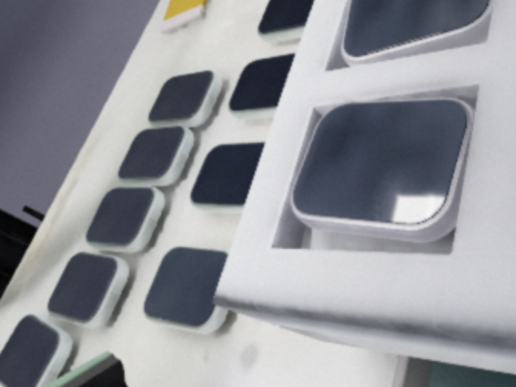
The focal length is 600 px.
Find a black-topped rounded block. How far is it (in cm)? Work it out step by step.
Position in the image: (125, 208)
Endpoints: (112, 250), (139, 187)
Span in pixels = √((139 − 112)² + (250 − 187)²) = 69 px
Real span ≈ 3.6 cm
Distance from the camera = focal length × real span ÷ span in pixels = 600 × 3.6 ÷ 69 = 31.3 cm
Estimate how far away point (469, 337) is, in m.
0.115
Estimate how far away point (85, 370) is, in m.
0.205
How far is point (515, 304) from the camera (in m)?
0.112
